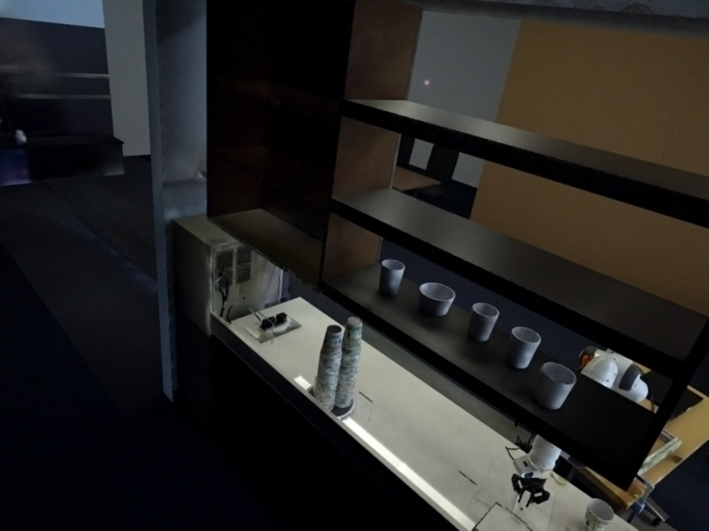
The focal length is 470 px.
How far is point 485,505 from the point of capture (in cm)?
174.0

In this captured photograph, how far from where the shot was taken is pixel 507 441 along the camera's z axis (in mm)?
2042

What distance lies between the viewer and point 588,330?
1084 millimetres

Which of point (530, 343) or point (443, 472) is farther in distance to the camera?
point (443, 472)

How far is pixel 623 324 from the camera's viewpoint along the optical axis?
3.512 feet

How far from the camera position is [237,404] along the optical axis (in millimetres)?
2463

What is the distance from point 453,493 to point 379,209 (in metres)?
1.102

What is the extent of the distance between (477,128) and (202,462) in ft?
8.012

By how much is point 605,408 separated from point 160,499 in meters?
2.272

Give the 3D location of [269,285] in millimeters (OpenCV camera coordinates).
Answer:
(-491, 118, 2725)

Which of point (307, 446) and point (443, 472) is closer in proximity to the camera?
point (443, 472)

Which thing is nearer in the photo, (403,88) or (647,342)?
(647,342)

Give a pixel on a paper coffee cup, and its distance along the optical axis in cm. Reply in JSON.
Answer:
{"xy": [603, 515], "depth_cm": 169.2}

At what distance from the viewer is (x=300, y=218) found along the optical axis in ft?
7.255

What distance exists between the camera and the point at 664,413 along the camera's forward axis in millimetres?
1013

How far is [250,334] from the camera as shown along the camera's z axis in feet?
8.127

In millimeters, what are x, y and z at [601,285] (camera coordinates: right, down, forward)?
(654, 54, 1246)

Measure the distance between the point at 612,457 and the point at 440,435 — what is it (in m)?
0.958
